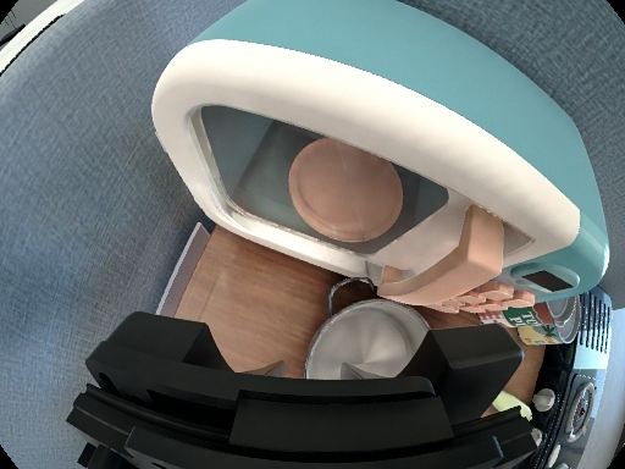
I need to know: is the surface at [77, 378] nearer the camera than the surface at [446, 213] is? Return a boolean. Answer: false
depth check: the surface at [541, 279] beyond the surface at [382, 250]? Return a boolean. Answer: false
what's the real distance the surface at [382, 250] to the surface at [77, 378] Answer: approx. 27.9 centimetres
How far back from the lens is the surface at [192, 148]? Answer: approx. 9.1 centimetres
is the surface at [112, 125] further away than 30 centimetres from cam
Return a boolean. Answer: false
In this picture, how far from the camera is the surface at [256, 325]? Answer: approx. 18.0 centimetres
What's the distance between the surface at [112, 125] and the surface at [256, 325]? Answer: approx. 18.7 centimetres
